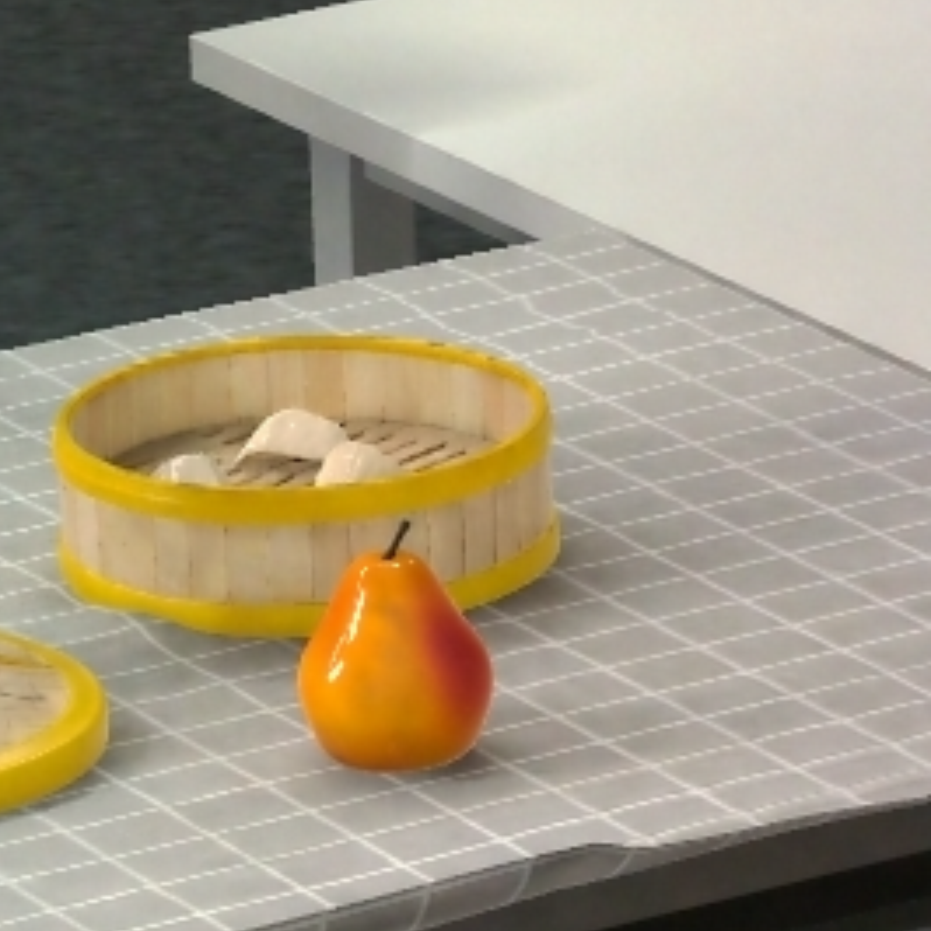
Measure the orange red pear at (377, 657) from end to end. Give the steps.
Physical size: about 8.4 cm
Edge pixels: (336, 591), (444, 762)
Size in pixels = sqrt((444 - 336)^2 + (762 - 591)^2) = 202 px
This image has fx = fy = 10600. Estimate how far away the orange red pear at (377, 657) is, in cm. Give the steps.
Distance from the camera = focal length * physical size / size in pixels = 10600 * 8.4 / 202 = 440.8 cm
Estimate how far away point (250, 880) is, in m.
4.329
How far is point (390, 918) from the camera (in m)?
4.219
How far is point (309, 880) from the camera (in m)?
4.326
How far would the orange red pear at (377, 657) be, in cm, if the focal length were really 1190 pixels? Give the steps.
Distance from the camera = focal length * physical size / size in pixels = 1190 * 8.4 / 202 = 49.5 cm
